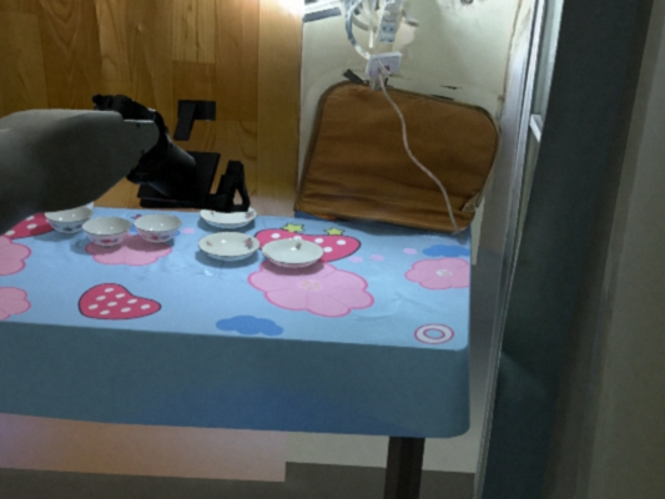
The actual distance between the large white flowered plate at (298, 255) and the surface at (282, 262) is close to 0.08 m.
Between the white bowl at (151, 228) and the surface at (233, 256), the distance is 0.21 m.
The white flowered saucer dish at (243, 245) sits 1.76 m from the camera.
